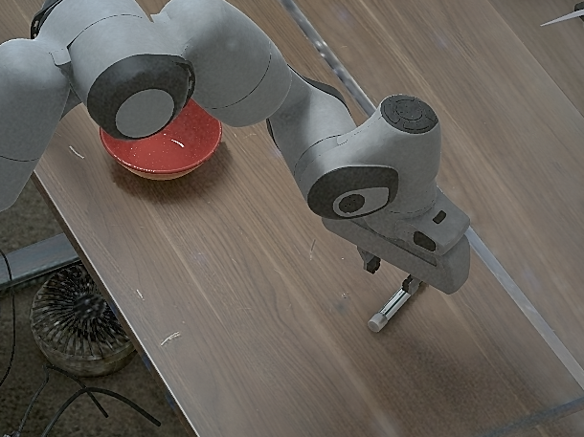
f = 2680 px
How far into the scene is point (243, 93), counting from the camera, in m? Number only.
2.97
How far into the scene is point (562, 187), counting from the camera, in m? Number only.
3.63
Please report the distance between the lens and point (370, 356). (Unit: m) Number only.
3.41
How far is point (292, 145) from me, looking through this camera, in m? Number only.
3.20
